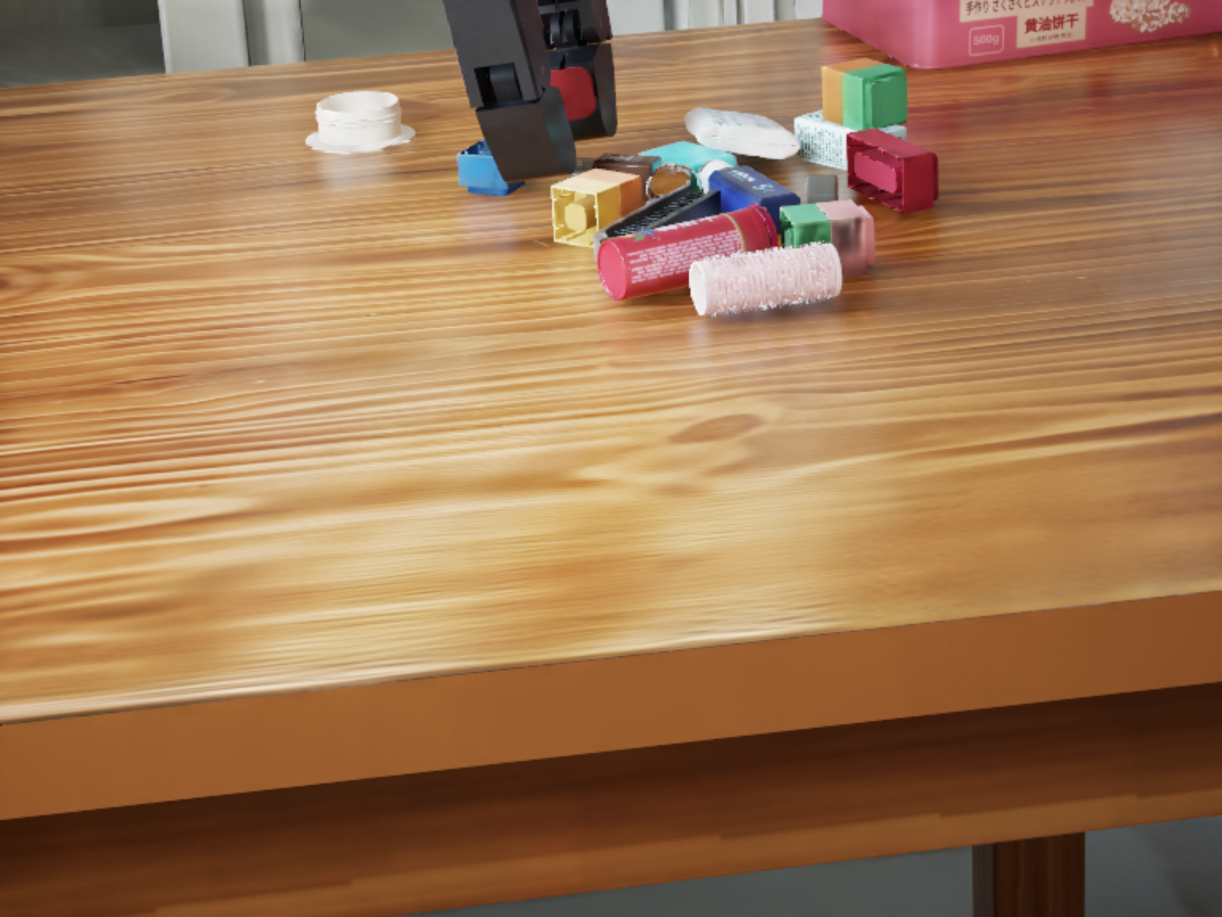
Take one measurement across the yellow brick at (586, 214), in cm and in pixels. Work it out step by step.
Actual size ~ 3.7 cm
Edges: (584, 180), (588, 247)
Size in pixels = sqrt((588 - 584)**2 + (247 - 180)**2) = 67 px
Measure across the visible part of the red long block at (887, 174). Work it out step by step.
Actual size ~ 3.7 cm
Edges: (877, 200), (903, 140)
Size in pixels = sqrt((903 - 877)**2 + (200 - 140)**2) = 65 px
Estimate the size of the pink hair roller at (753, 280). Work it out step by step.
Actual size ~ 7.6 cm
Edges: (690, 289), (841, 268)
Size in pixels = sqrt((841 - 690)**2 + (289 - 268)**2) = 152 px
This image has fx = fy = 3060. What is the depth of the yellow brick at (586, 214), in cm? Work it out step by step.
Distance = focal length * actual size / size in pixels = 3060 * 3.7 / 67 = 169.0 cm
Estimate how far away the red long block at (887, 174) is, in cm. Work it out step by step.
Distance = focal length * actual size / size in pixels = 3060 * 3.7 / 65 = 174.2 cm
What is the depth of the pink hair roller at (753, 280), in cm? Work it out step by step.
Distance = focal length * actual size / size in pixels = 3060 * 7.6 / 152 = 153.0 cm
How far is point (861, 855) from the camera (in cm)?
129.0
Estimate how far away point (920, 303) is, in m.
1.534
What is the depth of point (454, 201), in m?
1.747
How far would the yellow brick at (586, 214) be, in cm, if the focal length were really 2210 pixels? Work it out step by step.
Distance = focal length * actual size / size in pixels = 2210 * 3.7 / 67 = 122.0 cm
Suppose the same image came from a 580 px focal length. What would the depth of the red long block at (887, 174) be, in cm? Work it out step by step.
Distance = focal length * actual size / size in pixels = 580 * 3.7 / 65 = 33.0 cm
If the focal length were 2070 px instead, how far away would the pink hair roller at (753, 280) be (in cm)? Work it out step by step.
Distance = focal length * actual size / size in pixels = 2070 * 7.6 / 152 = 103.5 cm
